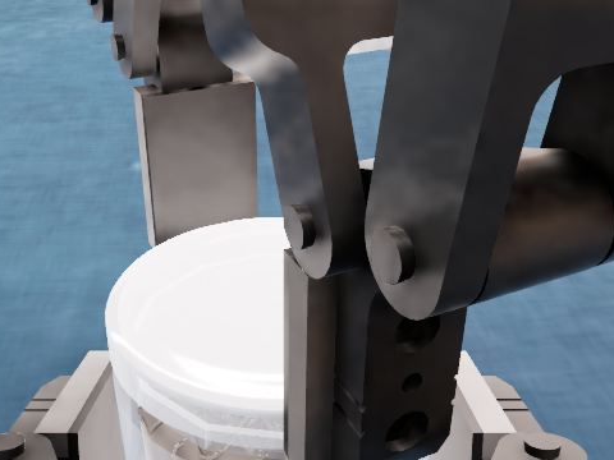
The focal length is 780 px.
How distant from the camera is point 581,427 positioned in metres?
0.170

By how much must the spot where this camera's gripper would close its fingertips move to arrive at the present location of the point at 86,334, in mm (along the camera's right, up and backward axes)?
(-50, 7, -43)

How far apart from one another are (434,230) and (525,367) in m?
0.135

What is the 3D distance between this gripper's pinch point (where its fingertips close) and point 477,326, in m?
0.069

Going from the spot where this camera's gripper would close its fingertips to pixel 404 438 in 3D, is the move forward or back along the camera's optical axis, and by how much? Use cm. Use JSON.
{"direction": "back", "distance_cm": 5.0}

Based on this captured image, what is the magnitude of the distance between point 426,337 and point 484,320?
0.113 meters

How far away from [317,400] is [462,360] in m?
0.053

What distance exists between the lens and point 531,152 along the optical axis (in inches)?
2.95

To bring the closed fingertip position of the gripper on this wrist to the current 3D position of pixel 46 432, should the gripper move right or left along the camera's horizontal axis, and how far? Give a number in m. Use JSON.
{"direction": "left", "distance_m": 0.033}

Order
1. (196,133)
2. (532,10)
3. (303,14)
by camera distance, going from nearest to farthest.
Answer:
1. (532,10)
2. (303,14)
3. (196,133)

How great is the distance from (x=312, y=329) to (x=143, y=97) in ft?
0.216

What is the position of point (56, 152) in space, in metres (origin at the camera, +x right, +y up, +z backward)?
(-0.094, 0.029, -0.292)

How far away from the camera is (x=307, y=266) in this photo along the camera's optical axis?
87mm

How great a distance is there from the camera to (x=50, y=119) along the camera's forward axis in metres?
0.321

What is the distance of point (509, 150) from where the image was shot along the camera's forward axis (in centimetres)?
5.7

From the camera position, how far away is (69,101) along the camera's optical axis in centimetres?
33.9

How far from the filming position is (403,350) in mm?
93

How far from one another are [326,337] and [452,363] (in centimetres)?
1.6

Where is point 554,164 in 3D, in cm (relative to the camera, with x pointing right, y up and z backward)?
(2.2, 0.6, -7.1)

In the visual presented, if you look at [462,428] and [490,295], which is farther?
[462,428]

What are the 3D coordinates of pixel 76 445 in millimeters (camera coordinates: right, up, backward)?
(-34, -32, -116)

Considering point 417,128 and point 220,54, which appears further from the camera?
point 220,54

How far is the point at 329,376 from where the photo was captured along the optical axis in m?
0.099

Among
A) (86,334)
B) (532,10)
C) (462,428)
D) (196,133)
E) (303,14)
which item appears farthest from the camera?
(86,334)

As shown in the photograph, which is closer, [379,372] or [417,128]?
[417,128]

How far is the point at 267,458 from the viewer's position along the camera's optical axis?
0.407ft
